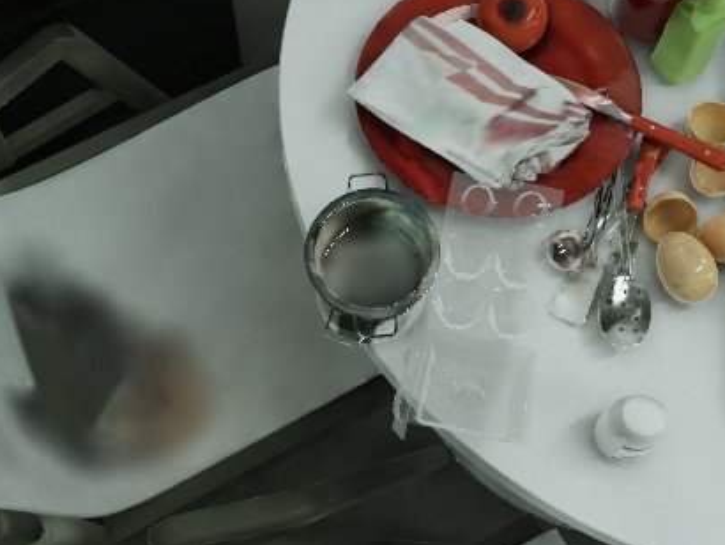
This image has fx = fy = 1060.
**Range to the metal pot near (398, 259)?
A. 0.102 m B. 0.207 m C. 0.423 m D. 0.860 m**
D.

**How far off is the clear plastic packaging near (467, 305) from whoever took this picture?
A. 0.897 m B. 1.769 m**
A.

**Given the white red towel near (481, 114) and the white chair near (80, 386), return the one farther from the camera.
A. the white chair B. the white red towel**
A.

**Identify whichever of pixel (193, 239) and pixel (541, 144) lies farther from the camera.
A. pixel (541, 144) B. pixel (193, 239)**
B.

**Is the camera more than 0.6 m away from pixel (340, 112)?
A. Yes B. No**
A.

**How far off is pixel (679, 330) from whoever took this picture?
A. 0.897 m B. 1.464 m**
A.

**I'd like the distance from the camera to pixel (481, 537).
A. 0.874 m B. 1.548 m**
B.

**How far back from the lens is pixel (282, 386)?
A. 0.777 m B. 1.158 m**
B.

